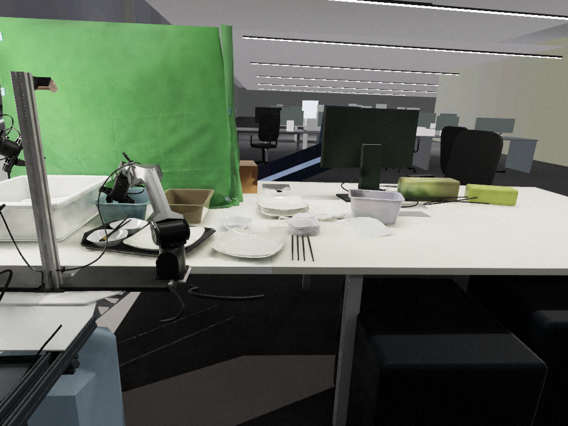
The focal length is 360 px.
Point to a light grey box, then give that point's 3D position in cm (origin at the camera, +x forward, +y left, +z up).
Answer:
(381, 201), at (159.9, -42.8, 5.2)

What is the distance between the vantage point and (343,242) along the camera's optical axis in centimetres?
139.3

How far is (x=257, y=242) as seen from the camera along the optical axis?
4.405 feet

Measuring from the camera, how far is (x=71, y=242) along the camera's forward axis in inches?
50.95

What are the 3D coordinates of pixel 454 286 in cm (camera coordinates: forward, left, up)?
(151.2, -70.6, -30.5)

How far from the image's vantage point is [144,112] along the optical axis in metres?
1.68

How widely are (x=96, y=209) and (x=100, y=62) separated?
64.6 centimetres

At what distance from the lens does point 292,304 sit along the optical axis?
239.2 cm

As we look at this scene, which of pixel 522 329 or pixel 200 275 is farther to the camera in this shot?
pixel 200 275

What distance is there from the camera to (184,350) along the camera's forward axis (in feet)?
6.24

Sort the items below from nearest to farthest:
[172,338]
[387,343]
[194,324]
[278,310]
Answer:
[387,343] < [172,338] < [194,324] < [278,310]

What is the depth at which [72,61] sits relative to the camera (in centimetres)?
158.5

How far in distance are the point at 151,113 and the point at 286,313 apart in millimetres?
1392

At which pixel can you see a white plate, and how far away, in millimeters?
(273, 204), 1780 millimeters

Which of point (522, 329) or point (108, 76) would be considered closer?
point (522, 329)

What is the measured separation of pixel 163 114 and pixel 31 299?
40.22 inches

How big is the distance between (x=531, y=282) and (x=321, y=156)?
3.614 ft

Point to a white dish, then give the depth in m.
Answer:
[300,219], 1.453 m

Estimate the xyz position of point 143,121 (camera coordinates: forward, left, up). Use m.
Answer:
(1.687, 0.649, 0.423)

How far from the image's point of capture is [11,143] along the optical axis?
1167 mm
